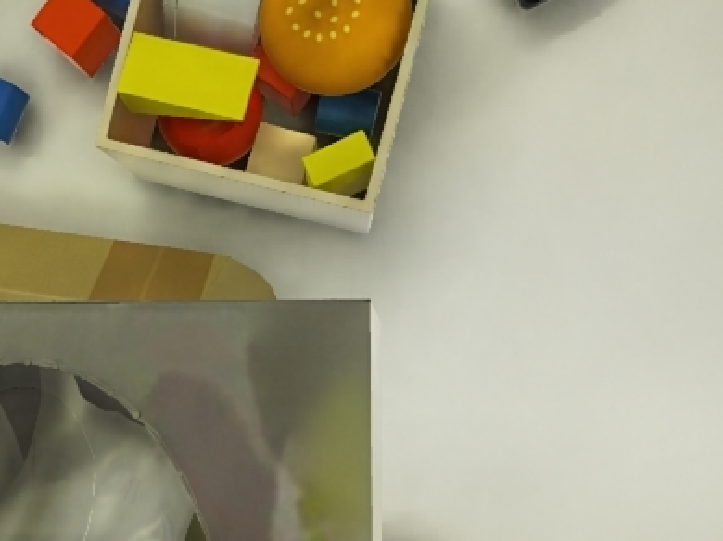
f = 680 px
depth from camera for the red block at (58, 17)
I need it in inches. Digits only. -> 13.7
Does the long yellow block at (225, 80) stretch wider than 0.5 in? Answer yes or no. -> yes
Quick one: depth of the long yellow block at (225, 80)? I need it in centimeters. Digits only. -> 30.5
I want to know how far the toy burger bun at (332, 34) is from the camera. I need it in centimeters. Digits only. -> 31.0
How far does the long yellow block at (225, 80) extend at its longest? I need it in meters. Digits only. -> 0.060
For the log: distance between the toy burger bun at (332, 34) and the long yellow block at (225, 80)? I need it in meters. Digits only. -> 0.054
